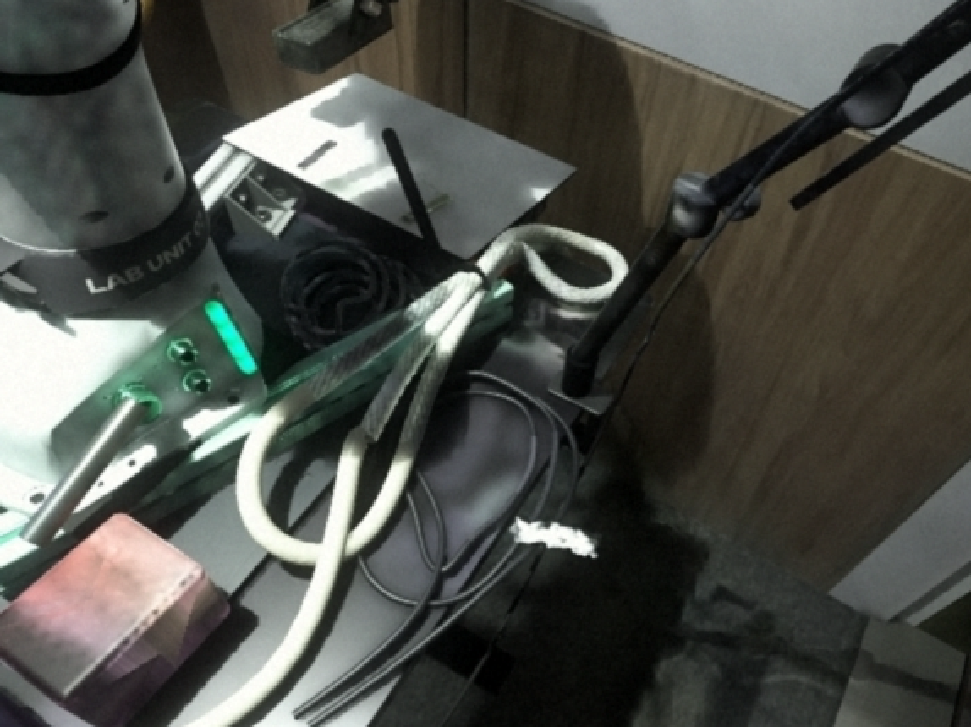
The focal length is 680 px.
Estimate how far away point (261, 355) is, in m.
0.525
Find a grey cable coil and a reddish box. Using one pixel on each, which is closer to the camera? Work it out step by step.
Grey cable coil: at (305, 271), depth ≈ 63.1 cm
Reddish box: at (137, 626), depth ≈ 37.6 cm
Comparison: 37.6 < 63.1
Closer to the camera: reddish box
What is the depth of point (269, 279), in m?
0.637
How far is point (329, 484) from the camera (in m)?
0.518
